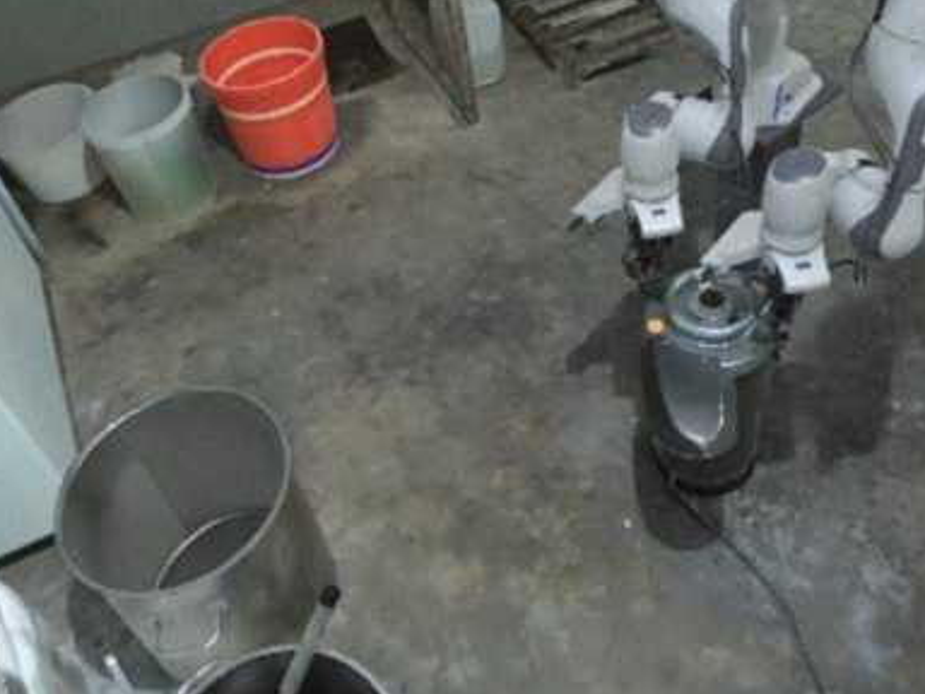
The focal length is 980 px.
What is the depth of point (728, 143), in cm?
149.2
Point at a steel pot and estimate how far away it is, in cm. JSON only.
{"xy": [244, 562], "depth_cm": 156.6}
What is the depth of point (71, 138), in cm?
281.2
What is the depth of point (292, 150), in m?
2.778
